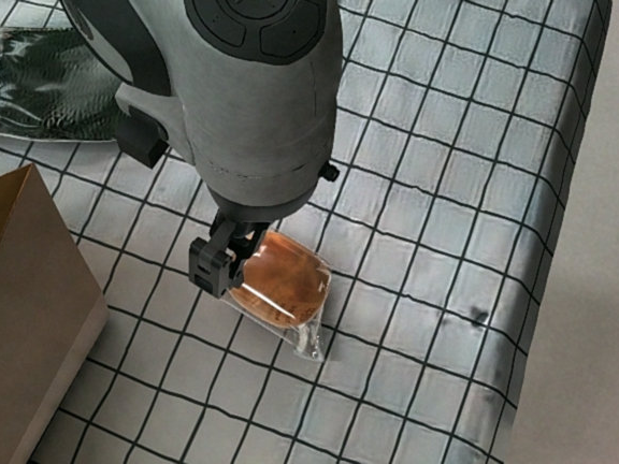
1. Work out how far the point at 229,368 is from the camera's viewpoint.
The distance between the lens and the point at 229,368 is 94.6 cm.
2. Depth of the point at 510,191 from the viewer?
From where the picture was taken, the point at 510,191 is about 100.3 cm away.
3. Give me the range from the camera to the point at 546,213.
The camera's distance to the point at 546,213 comes out to 101.3 cm.
